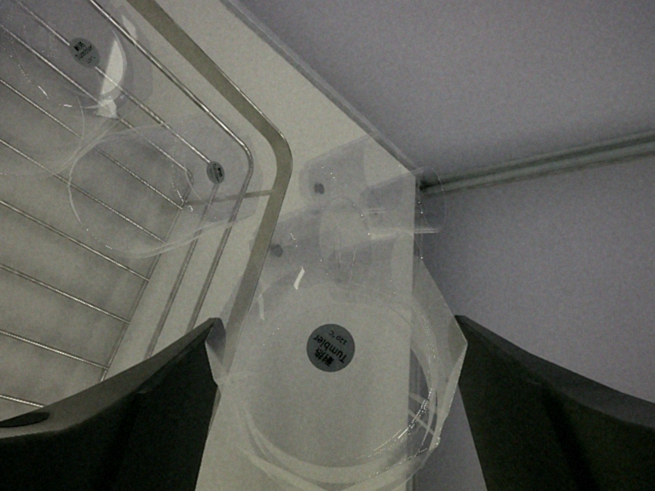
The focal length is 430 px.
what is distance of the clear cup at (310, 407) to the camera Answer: ~10.8 cm
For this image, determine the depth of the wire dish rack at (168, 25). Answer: ~23.0 cm
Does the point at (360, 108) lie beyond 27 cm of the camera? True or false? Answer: true
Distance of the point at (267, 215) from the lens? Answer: ~28.0 cm
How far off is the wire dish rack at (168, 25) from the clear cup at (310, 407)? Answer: ~21.5 cm
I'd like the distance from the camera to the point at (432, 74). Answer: ~53.8 cm
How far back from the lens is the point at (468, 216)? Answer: ~76.1 cm
